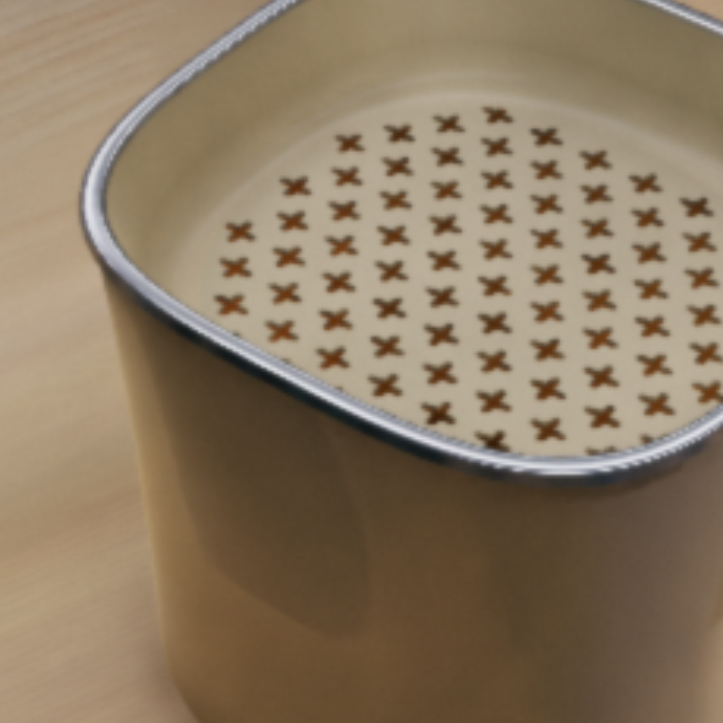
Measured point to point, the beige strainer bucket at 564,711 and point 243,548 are 7 centimeters apart.
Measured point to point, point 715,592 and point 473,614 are 5 centimeters apart.
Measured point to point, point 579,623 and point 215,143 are 13 centimeters apart.
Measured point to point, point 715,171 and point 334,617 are 13 centimeters apart.
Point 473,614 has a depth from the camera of 51 centimeters.
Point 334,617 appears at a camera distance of 53 centimeters.
